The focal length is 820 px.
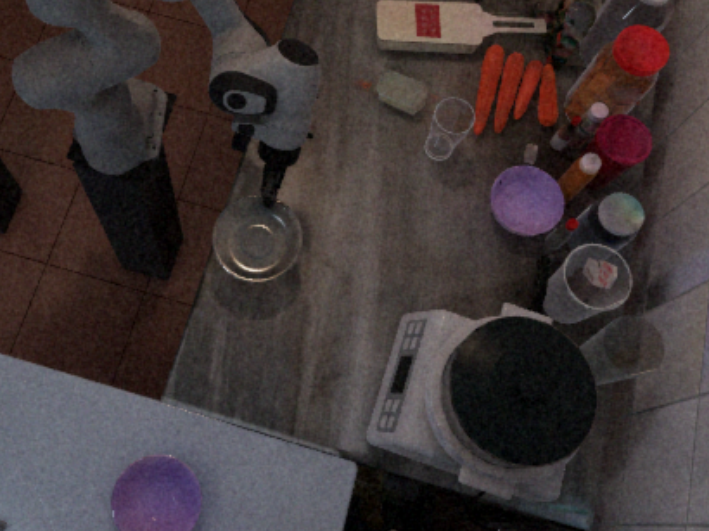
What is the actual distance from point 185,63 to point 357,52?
0.969 m

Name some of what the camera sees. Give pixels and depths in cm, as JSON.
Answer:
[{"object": "white kitchen utensil", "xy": [457, 25], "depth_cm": 176.9}, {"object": "orange carrot", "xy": [497, 56], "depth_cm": 177.5}, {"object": "purple bowl", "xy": [151, 492], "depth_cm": 146.1}, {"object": "silver metal plate", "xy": [246, 241], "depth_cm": 154.6}]

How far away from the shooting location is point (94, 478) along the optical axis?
1460 mm

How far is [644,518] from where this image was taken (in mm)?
1478

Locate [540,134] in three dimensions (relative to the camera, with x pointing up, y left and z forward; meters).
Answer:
(0.281, -0.393, 1.778)

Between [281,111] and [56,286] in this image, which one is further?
[56,286]

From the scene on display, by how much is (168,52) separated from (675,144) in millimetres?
1553

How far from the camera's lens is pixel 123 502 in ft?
4.675

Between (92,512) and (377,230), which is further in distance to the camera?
(377,230)

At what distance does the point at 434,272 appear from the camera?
1657 millimetres

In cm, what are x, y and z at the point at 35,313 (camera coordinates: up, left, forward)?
(-13.8, 90.1, 227.7)

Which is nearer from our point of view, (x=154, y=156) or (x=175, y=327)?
(x=154, y=156)

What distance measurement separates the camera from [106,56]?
1308mm

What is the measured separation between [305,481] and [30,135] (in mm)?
1503

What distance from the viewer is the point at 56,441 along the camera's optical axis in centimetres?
146.6

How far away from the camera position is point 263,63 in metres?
1.282

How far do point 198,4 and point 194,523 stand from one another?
2.825 ft

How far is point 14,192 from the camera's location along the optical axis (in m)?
2.310
